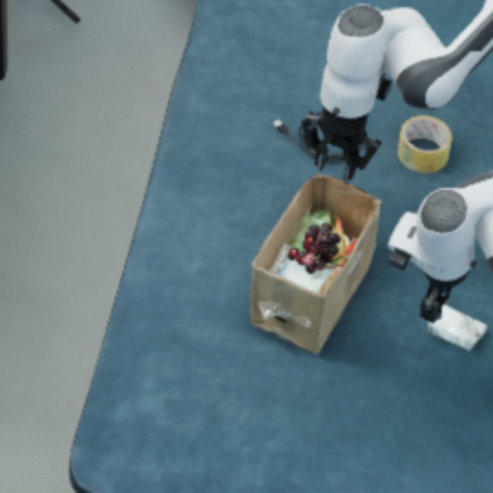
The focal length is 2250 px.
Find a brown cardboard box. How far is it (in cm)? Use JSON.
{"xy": [366, 216], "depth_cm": 379.5}
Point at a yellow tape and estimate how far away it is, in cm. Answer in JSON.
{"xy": [442, 134], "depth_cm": 403.2}
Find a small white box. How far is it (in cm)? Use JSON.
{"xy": [466, 336], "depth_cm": 375.3}
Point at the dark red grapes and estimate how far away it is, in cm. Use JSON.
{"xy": [327, 245], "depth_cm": 371.5}
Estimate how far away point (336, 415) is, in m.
3.654
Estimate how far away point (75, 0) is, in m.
5.258
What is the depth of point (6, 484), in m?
4.384
